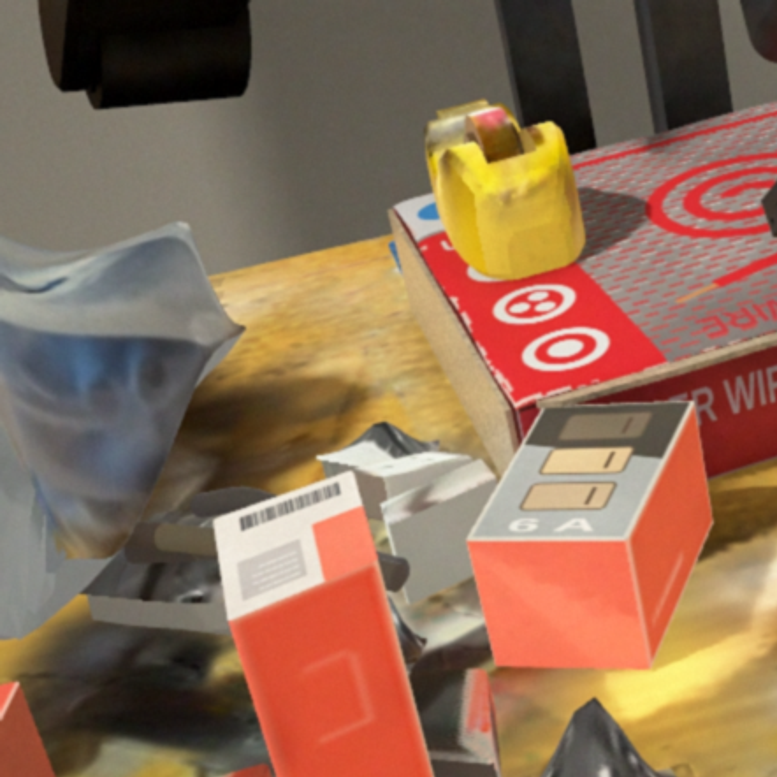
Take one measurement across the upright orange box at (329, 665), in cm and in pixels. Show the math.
Actual span: about 4.4 cm
Endpoints: (249, 687), (400, 646)
Apparent span = sqrt((400 - 249)^2 + (687 - 646)^2) = 156 px
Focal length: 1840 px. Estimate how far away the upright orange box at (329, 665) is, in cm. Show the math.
Distance from the camera = focal length * actual span / apparent span = 1840 * 4.4 / 156 = 51.9 cm
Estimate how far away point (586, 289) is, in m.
0.717
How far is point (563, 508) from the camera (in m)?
0.586
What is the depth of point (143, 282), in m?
0.722
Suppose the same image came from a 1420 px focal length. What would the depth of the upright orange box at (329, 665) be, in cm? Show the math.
Distance from the camera = focal length * actual span / apparent span = 1420 * 4.4 / 156 = 40.1 cm
